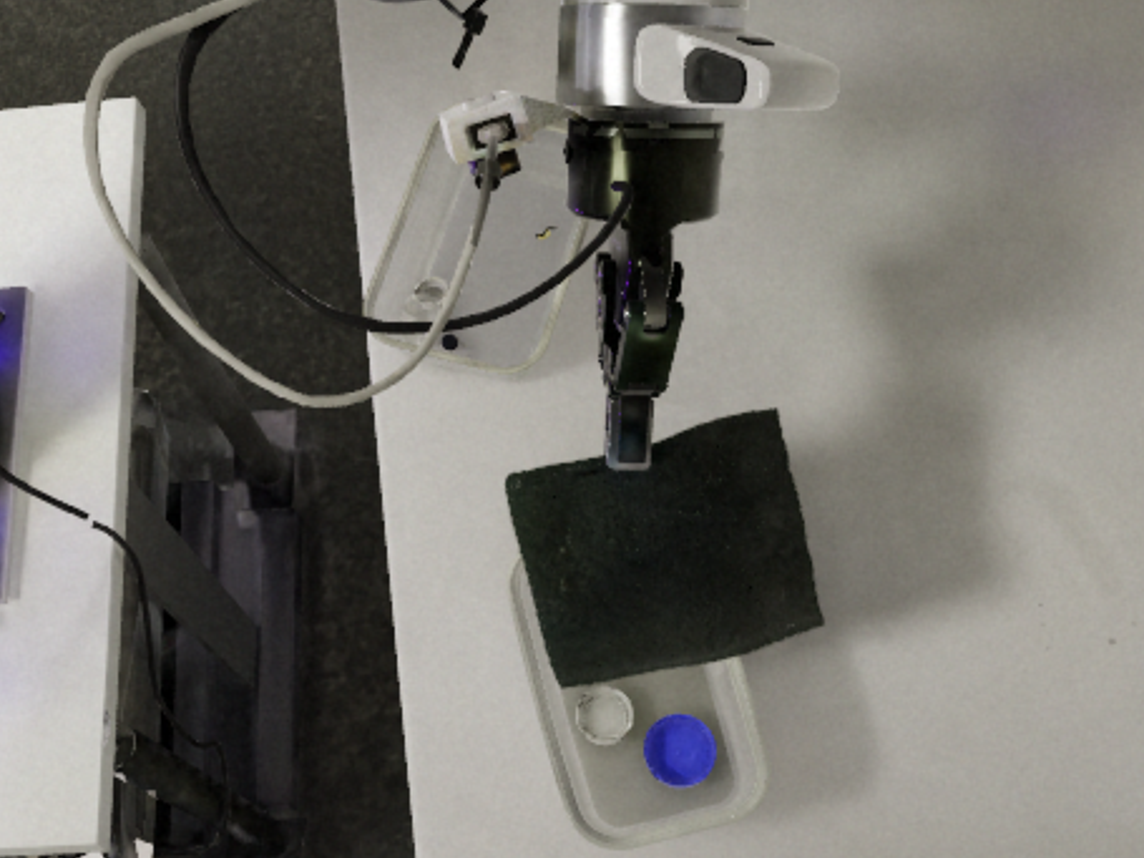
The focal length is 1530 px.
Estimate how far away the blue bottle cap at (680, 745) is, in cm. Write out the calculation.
True size ≈ 4.0 cm
Endpoints: (680, 714), (680, 787)
Size in pixels = 787 − 714 = 73 px
Depth = focal length × true size ÷ size in pixels = 1530 × 4.0 ÷ 73 = 83.8 cm
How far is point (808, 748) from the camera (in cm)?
85.0
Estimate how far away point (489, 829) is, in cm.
85.7
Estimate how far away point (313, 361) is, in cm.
197.4
